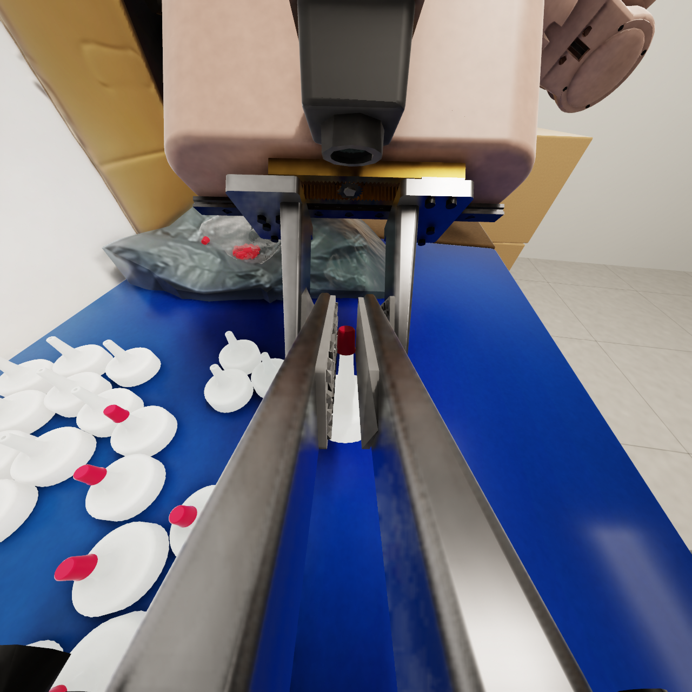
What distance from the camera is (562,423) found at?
176 mm

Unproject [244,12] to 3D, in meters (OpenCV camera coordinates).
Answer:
(-0.034, -0.111, 0.075)

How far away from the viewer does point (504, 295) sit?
0.947 ft

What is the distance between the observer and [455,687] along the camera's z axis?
1.4cm

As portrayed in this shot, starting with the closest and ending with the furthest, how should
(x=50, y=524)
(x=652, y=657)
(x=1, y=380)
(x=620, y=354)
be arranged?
1. (x=652, y=657)
2. (x=50, y=524)
3. (x=1, y=380)
4. (x=620, y=354)

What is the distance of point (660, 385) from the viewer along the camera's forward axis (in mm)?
1072

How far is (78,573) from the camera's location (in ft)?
0.30

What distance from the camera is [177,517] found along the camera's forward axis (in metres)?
0.10

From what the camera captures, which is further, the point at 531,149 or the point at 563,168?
the point at 563,168

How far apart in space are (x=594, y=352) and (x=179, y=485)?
1.78 meters

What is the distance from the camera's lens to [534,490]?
0.475 feet

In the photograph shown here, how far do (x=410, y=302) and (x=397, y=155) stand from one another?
5.3 centimetres

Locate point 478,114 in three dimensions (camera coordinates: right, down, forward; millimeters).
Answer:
(45, -79, 77)

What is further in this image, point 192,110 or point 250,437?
point 192,110

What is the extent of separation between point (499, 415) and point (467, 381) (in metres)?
0.04

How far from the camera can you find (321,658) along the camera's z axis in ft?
0.33

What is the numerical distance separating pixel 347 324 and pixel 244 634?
0.23 m
